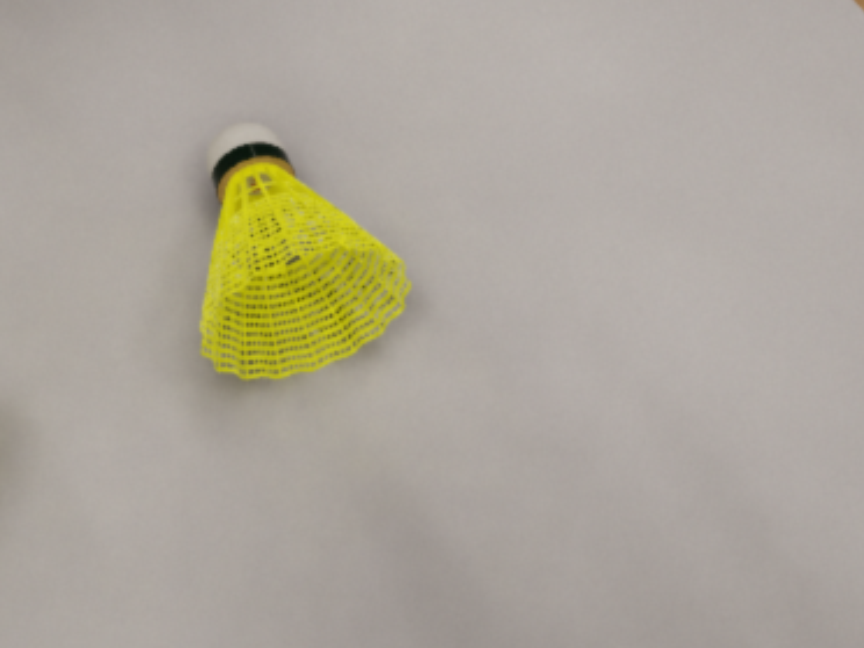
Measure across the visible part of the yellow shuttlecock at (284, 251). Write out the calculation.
Actual size ≈ 5.4 cm
Endpoints: (213, 249), (397, 256)
Size in pixels = sqrt((397 - 213)^2 + (256 - 249)^2) = 184 px
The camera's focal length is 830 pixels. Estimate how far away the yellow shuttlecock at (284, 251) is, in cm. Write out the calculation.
Depth = focal length * actual size / size in pixels = 830 * 5.4 / 184 = 24.4 cm
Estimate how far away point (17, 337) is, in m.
0.260
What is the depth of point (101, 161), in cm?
28.2
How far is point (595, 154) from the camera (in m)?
0.315
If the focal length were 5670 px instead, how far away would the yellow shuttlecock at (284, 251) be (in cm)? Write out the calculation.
Depth = focal length * actual size / size in pixels = 5670 * 5.4 / 184 = 166.4 cm
